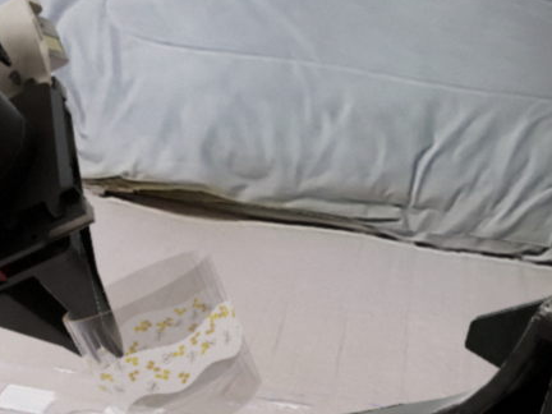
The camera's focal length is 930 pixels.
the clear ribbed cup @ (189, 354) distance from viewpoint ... 39.6 cm
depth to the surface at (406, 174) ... 116.5 cm
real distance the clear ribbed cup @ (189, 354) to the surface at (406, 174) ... 80.2 cm
